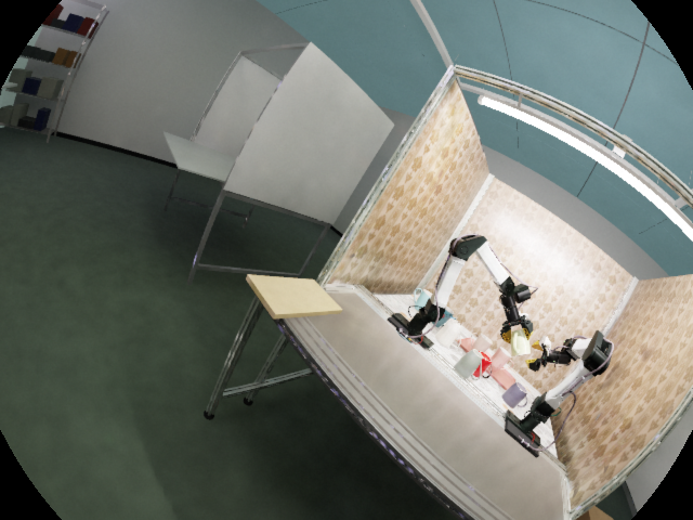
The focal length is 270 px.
estimated depth of the light tan slab at (299, 299) = 73.2cm
measured depth of the purple gray mug at (508, 395) = 85.2cm
the light green mug at (519, 338) z distance from camera = 85.5cm
